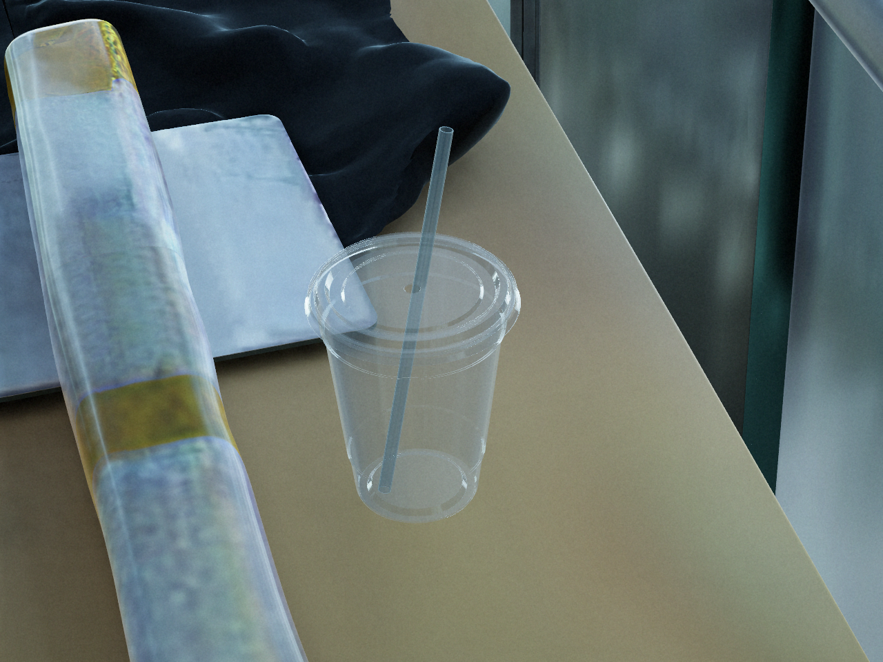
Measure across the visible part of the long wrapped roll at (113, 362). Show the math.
Real size ~ 7.0 cm
Edge pixels: (59, 378), (206, 335)
Size in pixels = sqrt((206 - 59)**2 + (378 - 335)**2) = 153 px
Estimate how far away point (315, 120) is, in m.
1.40
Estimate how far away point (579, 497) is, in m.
1.15
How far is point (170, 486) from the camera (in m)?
1.04
